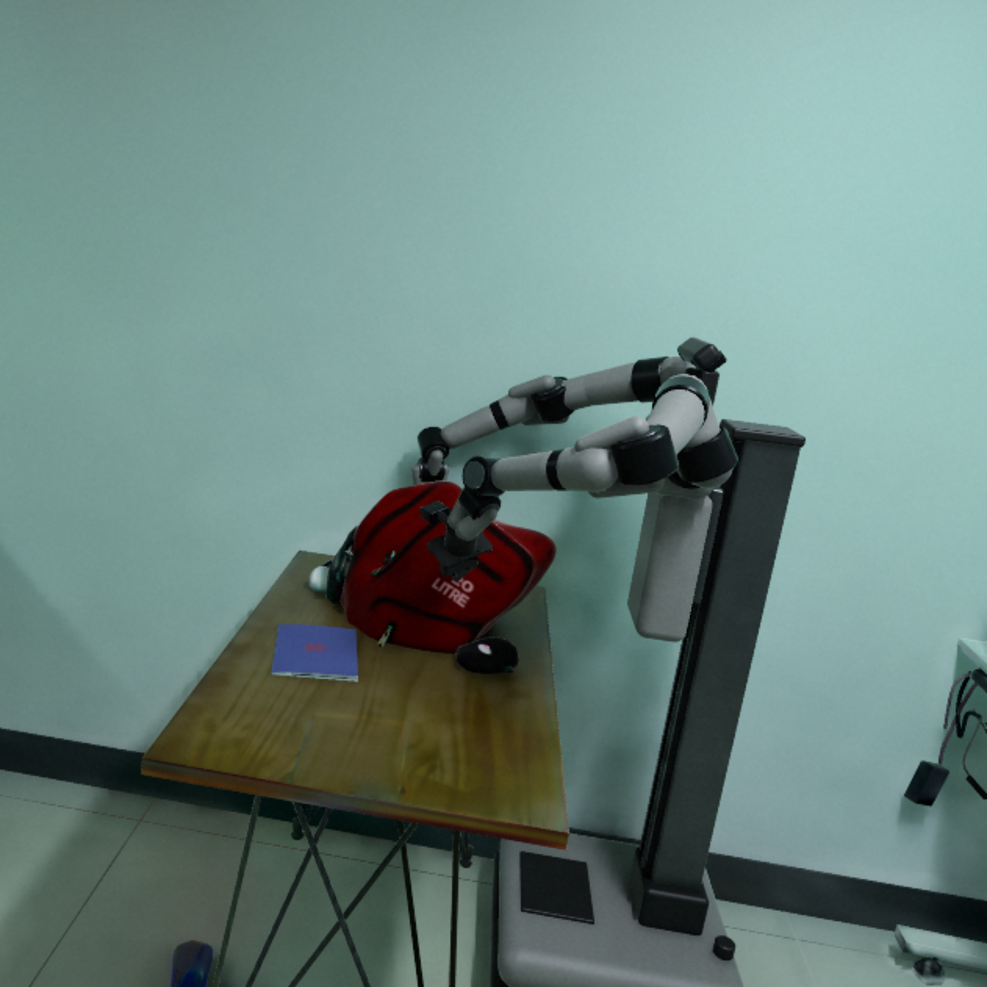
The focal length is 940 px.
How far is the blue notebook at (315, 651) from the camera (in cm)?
171.8
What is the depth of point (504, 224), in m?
2.049
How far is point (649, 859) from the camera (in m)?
1.914
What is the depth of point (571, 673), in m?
2.256
